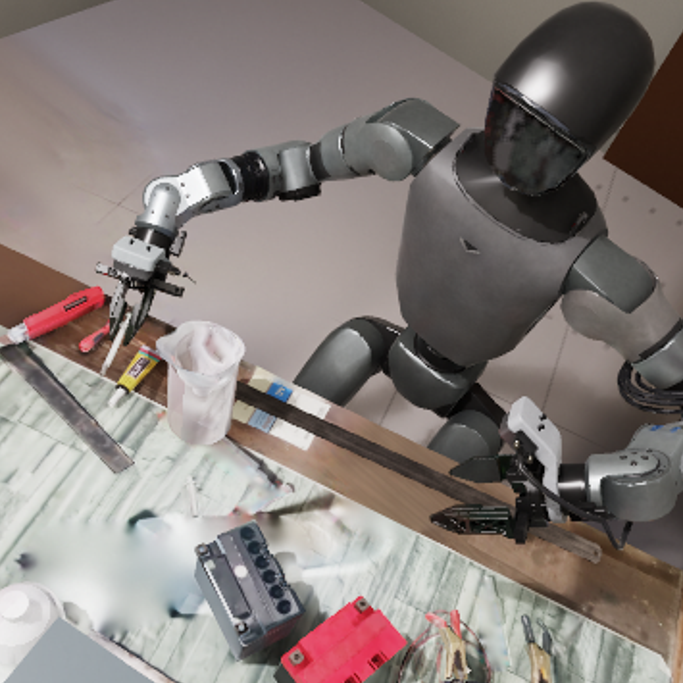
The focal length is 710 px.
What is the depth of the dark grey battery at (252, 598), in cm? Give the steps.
True size ≈ 13.1 cm
Opposite edges: (220, 534), (274, 642)
Apparent size = sqrt((274 - 220)^2 + (642 - 534)^2) = 121 px
Distance from the camera = focal length * true size / apparent size = 710 * 13.1 / 121 = 76.9 cm
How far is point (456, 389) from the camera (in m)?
1.048
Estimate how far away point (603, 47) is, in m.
0.558
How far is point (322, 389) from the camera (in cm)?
114.6
